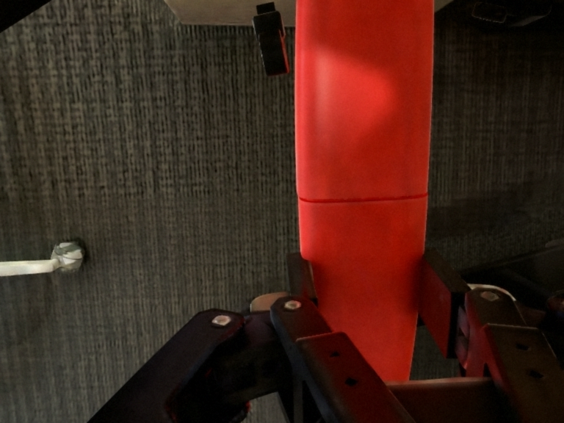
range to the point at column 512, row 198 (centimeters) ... 93.8
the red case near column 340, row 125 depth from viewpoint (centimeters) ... 14.1
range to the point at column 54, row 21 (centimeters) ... 85.2
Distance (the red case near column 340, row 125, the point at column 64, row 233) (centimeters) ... 89.6
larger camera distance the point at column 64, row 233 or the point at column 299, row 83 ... point at column 64, row 233
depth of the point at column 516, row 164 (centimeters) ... 92.6
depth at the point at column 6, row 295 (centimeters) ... 93.6
